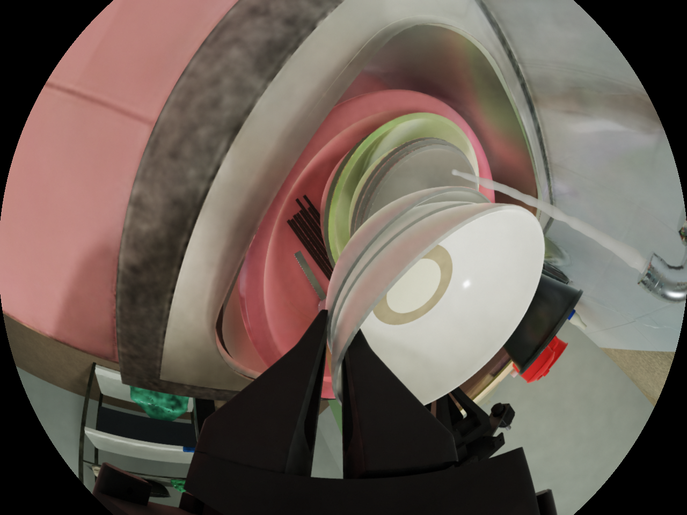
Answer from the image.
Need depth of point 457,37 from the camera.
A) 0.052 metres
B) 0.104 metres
B)
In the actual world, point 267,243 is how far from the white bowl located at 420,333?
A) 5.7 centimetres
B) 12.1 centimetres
B)
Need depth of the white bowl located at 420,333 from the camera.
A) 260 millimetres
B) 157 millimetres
B)
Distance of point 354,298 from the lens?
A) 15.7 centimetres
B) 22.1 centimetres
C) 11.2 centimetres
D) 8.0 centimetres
D)
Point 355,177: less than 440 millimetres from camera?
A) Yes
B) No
A)
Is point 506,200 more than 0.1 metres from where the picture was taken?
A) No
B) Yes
B)
